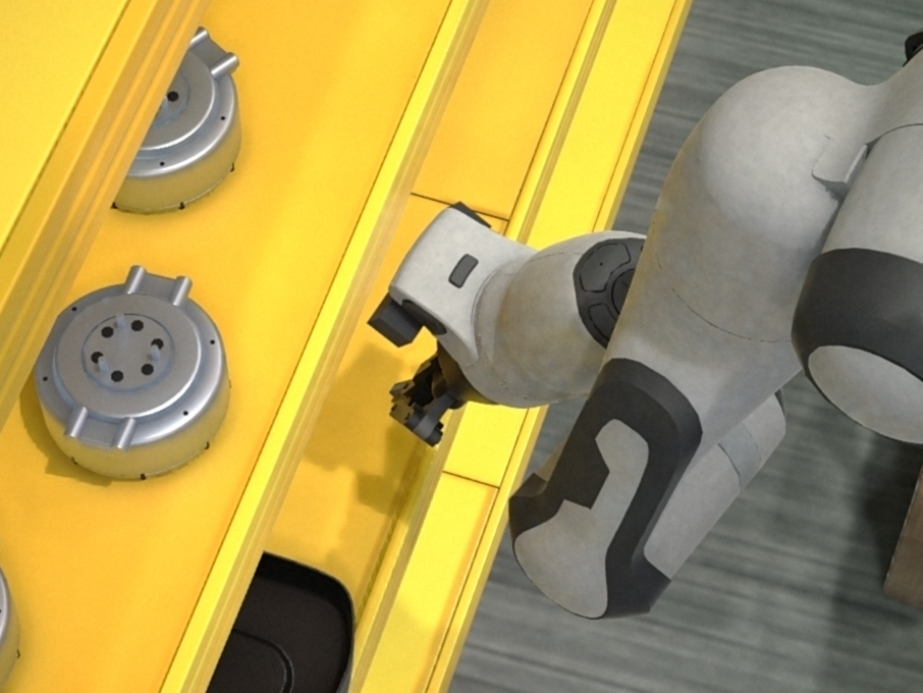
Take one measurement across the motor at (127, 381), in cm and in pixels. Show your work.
Actual size ≈ 9.6 cm
Edges: (46, 425), (218, 332)
Size in the image = √((218 − 46)² + (425 − 332)²) = 196 px
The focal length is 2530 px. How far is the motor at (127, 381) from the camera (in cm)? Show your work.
Distance = focal length × actual size ÷ size in the image = 2530 × 9.6 ÷ 196 = 123.9 cm
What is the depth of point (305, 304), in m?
1.308
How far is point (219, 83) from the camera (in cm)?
133.8
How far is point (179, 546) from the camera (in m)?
1.235
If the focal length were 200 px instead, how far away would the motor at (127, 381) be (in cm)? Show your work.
Distance = focal length × actual size ÷ size in the image = 200 × 9.6 ÷ 196 = 9.8 cm
